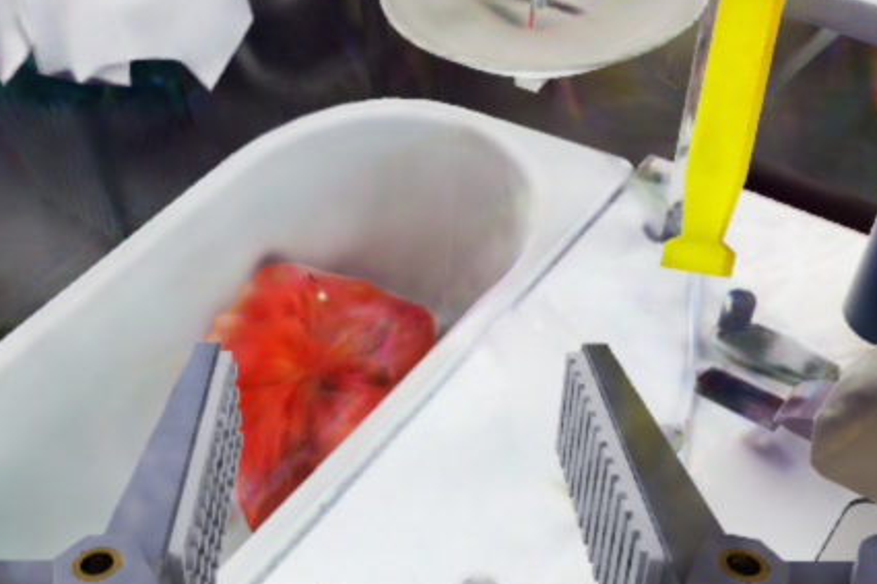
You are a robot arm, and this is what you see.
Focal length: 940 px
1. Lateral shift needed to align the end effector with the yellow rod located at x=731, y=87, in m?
0.064 metres right
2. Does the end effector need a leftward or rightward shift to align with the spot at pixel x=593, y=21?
right
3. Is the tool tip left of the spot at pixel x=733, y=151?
yes
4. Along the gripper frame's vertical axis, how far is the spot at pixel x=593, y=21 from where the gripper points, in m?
0.024 metres up
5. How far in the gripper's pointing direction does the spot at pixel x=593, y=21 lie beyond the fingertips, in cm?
approx. 22.0 centimetres
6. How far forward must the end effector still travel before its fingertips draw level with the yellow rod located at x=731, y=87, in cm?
approx. 2.8 centimetres
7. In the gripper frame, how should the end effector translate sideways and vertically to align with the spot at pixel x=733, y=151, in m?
0.065 metres right; 0.039 metres up
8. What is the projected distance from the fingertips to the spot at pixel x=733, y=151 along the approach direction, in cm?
approx. 2.4 centimetres
